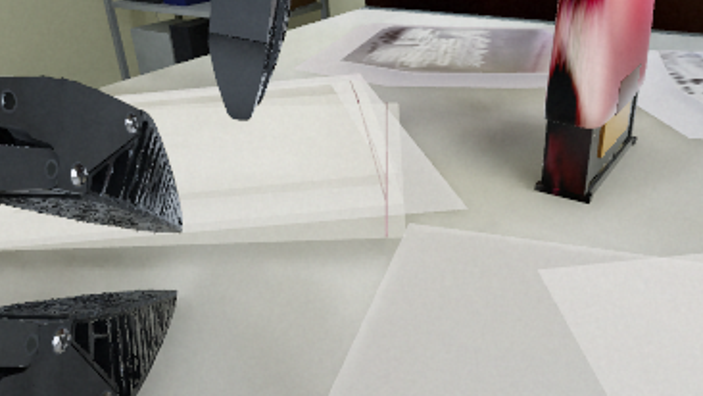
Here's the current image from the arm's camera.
Q1. Hey, which is nearer the camera, the flat bag at pixel (342, 100) or the surface at (698, 210)?
A1. surface at (698, 210)

Q2. Out of the surface at (621, 97) and the surface at (542, 39), which is closer in?
A2. surface at (621, 97)

Q3. Of the surface at (145, 193) and the surface at (229, 247), is the latter farther from the camera?
A3. yes

Q4. Not the pixel distance, the real one: how far is the surface at (145, 193) from the flat bag at pixel (342, 100) (inches)? Number only.
A4. 7.9

Q5. What's the straight distance from the surface at (48, 210) over to the surface at (698, 210) (inches)? Number only.
A5. 8.9

Q6. Depth-wise, the surface at (48, 210) or the surface at (500, 45): which comes first?
A6. surface at (48, 210)

Q7. Now find how far the surface at (542, 39) is from the surface at (500, 45). (in inches) Number only.
A7. 1.6

